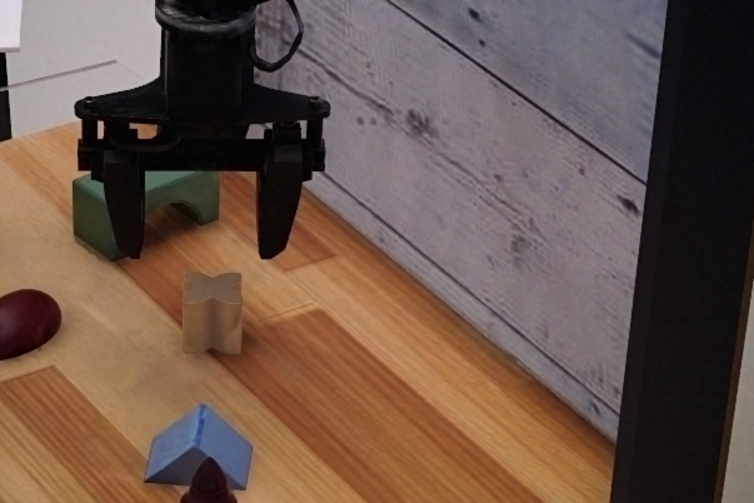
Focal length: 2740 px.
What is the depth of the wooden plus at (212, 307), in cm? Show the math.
Actual span ≈ 2.9 cm
Endpoints: (212, 277), (212, 347)
Apparent span = 347 - 277 = 70 px
Distance = focal length * actual span / apparent span = 2740 * 2.9 / 70 = 113.5 cm
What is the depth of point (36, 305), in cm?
114.5
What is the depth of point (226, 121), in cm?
108.4
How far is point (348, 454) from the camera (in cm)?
108.6
